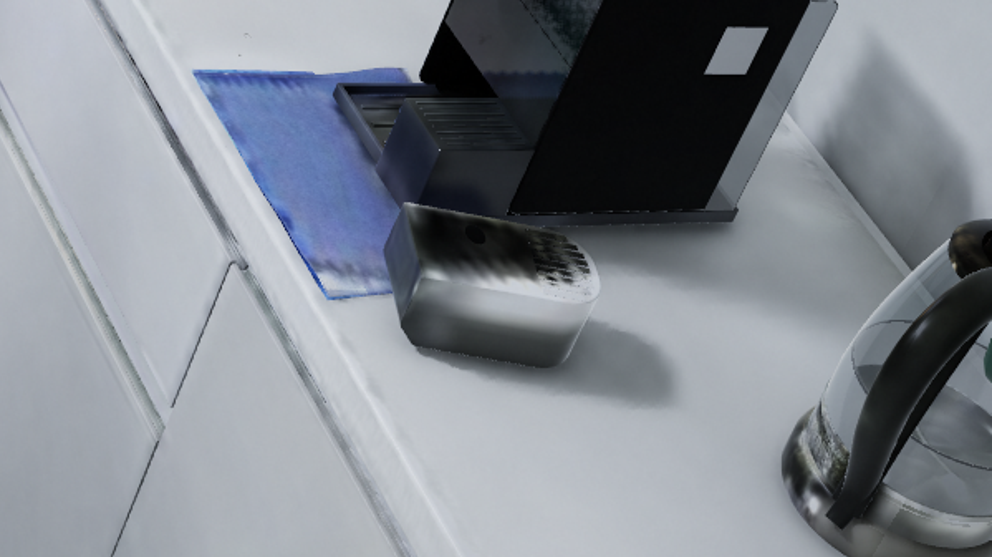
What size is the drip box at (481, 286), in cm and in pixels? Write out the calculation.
Real size ≈ 15.3 cm
Opposite edges: (387, 269), (592, 307)
Apparent size = √((592 - 387)² + (307 - 269)²) = 208 px
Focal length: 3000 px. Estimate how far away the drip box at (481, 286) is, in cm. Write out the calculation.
Distance = focal length × real size / apparent size = 3000 × 15.3 / 208 = 220.7 cm
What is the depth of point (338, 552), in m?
2.163
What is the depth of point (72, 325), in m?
2.538
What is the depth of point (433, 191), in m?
2.279
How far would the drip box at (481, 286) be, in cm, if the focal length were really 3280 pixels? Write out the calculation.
Distance = focal length × real size / apparent size = 3280 × 15.3 / 208 = 241.3 cm
